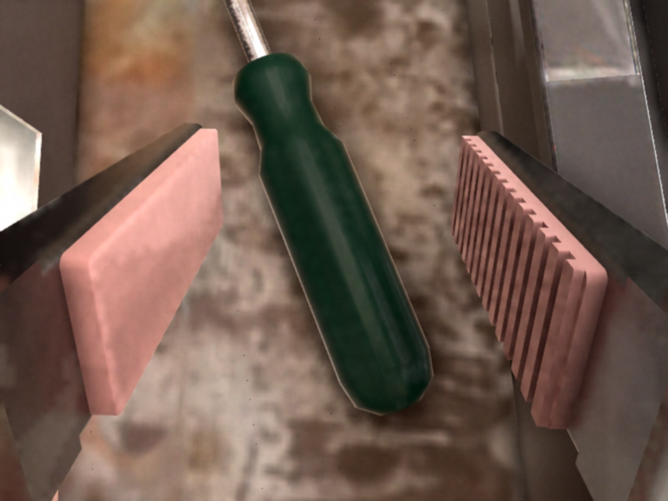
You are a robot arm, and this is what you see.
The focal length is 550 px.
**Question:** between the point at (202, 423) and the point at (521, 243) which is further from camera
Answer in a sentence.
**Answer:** The point at (202, 423) is more distant.

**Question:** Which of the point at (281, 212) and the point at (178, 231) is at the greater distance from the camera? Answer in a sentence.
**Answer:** It would be the point at (281, 212).

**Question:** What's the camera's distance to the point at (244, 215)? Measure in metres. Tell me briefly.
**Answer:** Estimated at 0.14 m.

